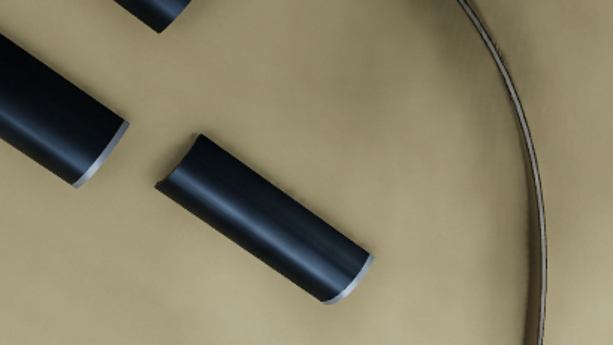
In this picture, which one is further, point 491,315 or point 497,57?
point 491,315

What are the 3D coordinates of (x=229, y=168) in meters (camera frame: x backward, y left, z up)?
(-0.108, 0.008, 0.000)

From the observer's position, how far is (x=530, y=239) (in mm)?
115

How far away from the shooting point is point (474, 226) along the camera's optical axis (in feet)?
0.373

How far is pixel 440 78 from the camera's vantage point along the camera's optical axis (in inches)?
4.14

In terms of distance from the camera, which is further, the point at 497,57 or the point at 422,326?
the point at 422,326

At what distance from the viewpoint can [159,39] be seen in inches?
4.06

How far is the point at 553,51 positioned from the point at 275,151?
1.19 inches

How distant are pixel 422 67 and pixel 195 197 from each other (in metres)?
0.027

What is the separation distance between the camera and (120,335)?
0.121 m

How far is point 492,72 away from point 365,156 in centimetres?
1.6

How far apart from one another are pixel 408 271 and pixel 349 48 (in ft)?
0.092

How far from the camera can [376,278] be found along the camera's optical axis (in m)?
0.117

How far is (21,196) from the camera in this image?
0.112 m

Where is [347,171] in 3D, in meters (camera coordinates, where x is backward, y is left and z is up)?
(-0.110, -0.004, 0.000)

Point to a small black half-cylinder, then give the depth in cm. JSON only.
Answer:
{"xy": [232, 212], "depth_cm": 11.0}

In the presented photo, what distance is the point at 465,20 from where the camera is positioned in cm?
10.2
